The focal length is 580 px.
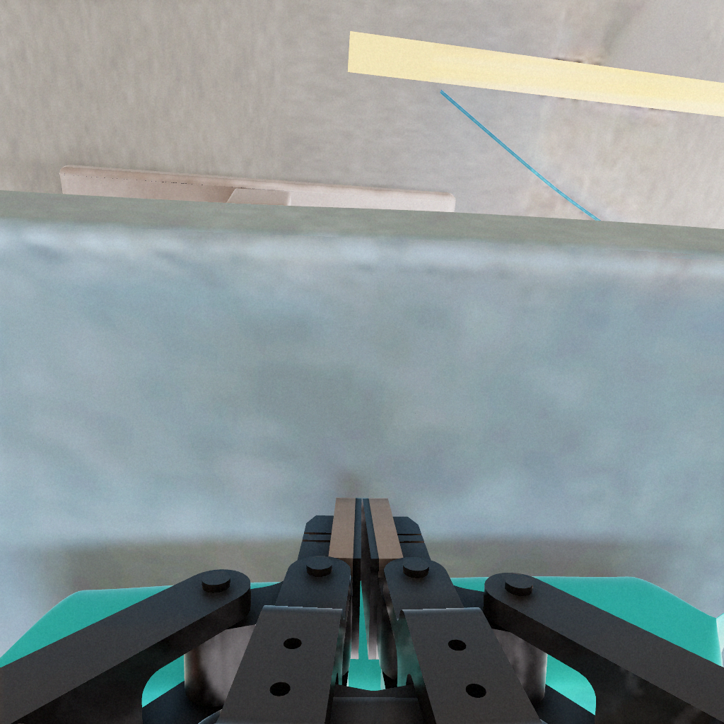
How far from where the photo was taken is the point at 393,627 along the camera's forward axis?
9.7 cm

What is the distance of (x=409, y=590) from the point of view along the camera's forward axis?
0.103m

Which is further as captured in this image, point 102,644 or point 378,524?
point 378,524

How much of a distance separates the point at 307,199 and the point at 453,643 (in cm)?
80.3

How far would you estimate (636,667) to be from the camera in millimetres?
83

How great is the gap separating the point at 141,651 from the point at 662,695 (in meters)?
0.073

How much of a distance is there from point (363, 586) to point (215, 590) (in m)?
0.048

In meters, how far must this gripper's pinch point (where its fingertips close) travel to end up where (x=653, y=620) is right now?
0.081

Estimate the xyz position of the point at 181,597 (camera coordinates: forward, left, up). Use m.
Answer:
(0.099, 0.031, -0.040)

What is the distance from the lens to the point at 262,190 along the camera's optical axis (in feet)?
2.675

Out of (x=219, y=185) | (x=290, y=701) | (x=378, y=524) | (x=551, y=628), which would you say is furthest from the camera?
(x=219, y=185)

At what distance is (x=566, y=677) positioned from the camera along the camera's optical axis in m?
0.141

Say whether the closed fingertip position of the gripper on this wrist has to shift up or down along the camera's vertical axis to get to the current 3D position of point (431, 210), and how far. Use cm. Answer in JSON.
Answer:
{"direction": "up", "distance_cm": 26.9}

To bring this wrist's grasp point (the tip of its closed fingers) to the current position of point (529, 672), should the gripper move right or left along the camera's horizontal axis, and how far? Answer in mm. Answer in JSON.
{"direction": "right", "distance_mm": 29}

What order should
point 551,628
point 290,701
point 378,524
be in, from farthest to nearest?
point 378,524
point 551,628
point 290,701

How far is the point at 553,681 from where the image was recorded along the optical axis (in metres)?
0.140

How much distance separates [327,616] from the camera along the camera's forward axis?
3.37 inches

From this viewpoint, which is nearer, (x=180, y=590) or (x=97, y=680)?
(x=97, y=680)

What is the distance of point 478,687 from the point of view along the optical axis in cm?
7.2

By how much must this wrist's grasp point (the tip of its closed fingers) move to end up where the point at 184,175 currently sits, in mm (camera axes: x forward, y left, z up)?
(665, 249, 308)

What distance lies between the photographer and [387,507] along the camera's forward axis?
14.4 cm

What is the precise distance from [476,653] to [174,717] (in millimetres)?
55

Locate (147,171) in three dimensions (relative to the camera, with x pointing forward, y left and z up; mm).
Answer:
(816, 303, 269)

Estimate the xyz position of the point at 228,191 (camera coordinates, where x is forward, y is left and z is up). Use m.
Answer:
(0.819, 0.189, 0.242)
